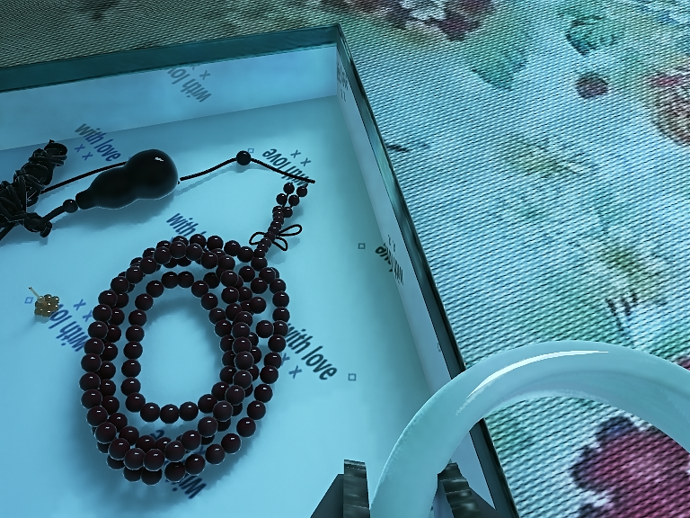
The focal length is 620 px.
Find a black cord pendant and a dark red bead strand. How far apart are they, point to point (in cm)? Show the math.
Black cord pendant: pixel (154, 183), depth ≈ 21.7 cm
Dark red bead strand: pixel (244, 353), depth ≈ 18.3 cm
Gap across the image ≈ 6.6 cm
Depth gap = 21.7 - 18.3 = 3.4 cm
Distance = √(gap across the image² + depth gap²) = √(6.6² + 3.4²) = 7.4 cm
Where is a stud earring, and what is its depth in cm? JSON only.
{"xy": [50, 305], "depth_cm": 20.2}
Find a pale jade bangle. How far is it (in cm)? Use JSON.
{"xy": [450, 418], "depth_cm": 8.9}
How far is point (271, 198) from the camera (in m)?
0.227
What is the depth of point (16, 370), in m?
0.192
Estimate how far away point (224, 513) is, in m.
0.170
